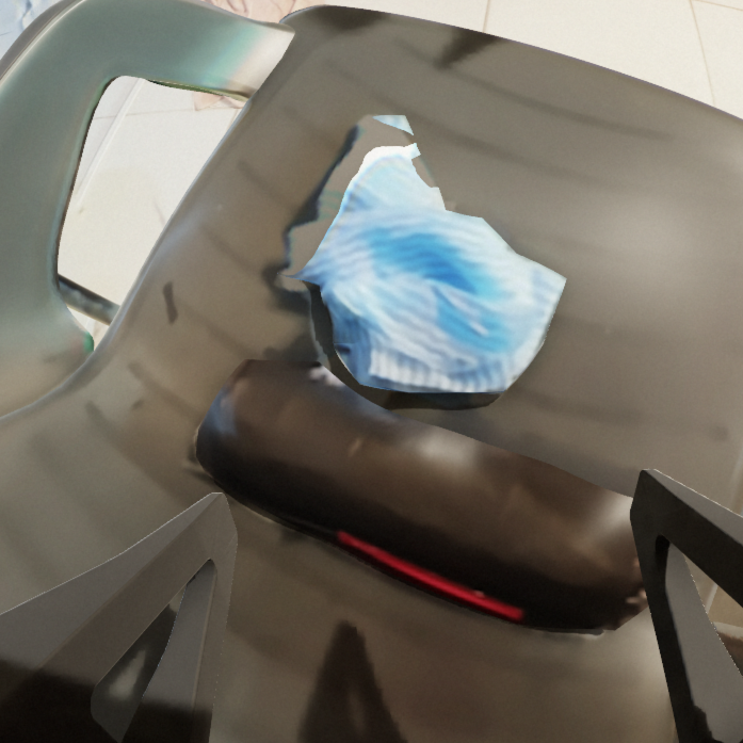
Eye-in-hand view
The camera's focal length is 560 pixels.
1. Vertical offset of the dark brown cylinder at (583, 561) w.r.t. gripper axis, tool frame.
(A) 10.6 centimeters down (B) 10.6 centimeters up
(A)
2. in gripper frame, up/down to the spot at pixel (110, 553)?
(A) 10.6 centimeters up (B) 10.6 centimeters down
(B)
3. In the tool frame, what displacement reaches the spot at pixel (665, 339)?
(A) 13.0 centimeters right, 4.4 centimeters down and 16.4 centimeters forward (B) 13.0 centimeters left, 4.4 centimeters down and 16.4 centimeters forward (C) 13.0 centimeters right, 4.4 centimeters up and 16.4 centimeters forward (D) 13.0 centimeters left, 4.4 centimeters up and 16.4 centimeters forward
(A)
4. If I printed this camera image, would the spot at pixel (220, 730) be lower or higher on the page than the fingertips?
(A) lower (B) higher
(A)
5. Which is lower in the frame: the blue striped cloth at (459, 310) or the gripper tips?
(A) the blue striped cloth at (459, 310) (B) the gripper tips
(B)
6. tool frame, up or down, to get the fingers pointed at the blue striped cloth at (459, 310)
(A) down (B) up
(A)
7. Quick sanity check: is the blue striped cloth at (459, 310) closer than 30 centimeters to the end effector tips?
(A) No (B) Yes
(B)
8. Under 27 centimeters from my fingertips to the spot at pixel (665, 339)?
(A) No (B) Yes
(B)
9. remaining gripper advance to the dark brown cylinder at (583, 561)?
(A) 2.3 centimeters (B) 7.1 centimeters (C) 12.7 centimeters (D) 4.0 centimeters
(B)
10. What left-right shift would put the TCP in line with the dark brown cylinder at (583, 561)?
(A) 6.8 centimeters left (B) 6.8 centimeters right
(B)
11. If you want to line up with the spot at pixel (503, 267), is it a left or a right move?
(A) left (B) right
(B)
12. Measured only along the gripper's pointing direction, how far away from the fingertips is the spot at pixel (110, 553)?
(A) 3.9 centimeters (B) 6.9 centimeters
(B)
